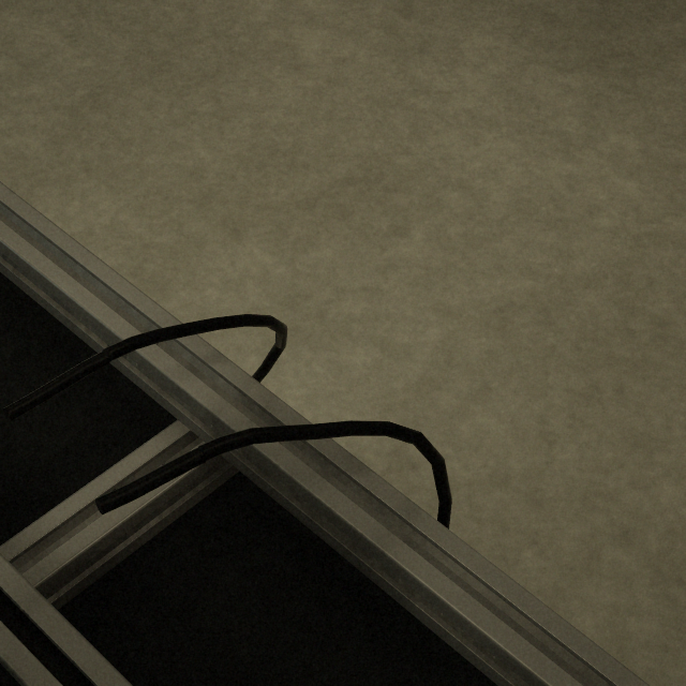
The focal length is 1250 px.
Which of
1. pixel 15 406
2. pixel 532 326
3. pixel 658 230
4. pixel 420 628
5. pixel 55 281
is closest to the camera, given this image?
pixel 15 406

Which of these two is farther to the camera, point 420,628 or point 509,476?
point 509,476

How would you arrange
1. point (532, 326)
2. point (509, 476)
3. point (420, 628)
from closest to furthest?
point (420, 628)
point (509, 476)
point (532, 326)

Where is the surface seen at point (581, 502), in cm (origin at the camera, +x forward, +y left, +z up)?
(120.8, -23.1, -15.4)

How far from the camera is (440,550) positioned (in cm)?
35.4

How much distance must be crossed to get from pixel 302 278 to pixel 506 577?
1074 millimetres

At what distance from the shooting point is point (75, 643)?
328 millimetres

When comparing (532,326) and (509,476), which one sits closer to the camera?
(509,476)

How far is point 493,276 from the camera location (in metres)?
1.422

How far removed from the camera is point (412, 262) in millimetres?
1433

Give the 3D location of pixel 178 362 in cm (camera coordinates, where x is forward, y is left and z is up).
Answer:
(39.7, 5.2, -0.6)

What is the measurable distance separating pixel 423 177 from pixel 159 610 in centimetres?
120.3

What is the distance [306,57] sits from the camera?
1.706 meters

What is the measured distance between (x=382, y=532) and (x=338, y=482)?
0.026 m

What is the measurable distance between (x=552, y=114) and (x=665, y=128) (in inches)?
5.78

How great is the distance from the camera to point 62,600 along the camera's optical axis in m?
0.377

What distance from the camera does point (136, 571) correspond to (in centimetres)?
38.9

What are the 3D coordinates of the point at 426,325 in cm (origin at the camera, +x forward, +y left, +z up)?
(136.4, -9.1, 1.9)

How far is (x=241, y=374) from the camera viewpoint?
395 millimetres

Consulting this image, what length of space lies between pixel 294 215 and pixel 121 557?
1.113 meters

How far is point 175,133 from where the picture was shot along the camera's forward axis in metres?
1.580

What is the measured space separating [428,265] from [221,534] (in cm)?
105.0

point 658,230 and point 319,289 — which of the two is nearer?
point 319,289
